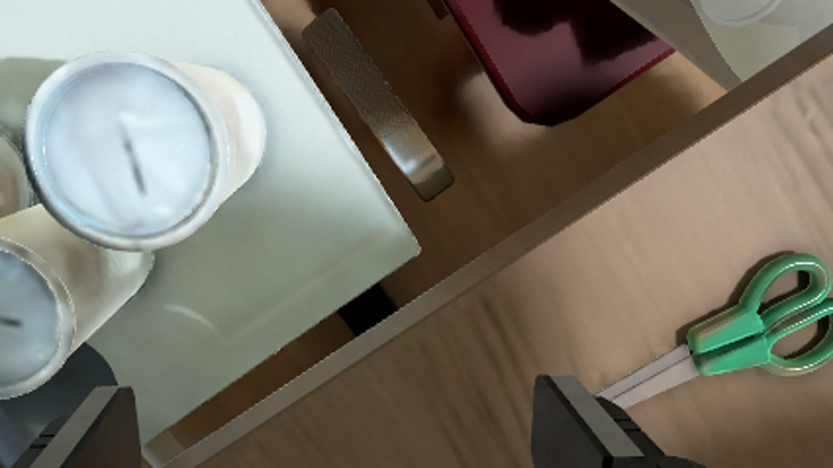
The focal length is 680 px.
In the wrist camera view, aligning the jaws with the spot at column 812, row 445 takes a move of 215 millimeters right and 83 millimeters down.
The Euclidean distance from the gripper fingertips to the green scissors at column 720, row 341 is 208 millimeters.
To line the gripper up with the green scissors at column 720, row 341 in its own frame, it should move 161 millimeters right and 30 millimeters down.
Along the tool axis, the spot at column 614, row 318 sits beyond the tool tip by 137 millimeters.
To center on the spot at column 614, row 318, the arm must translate right.
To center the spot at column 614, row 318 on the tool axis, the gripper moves 120 millimeters right and 23 millimeters down.
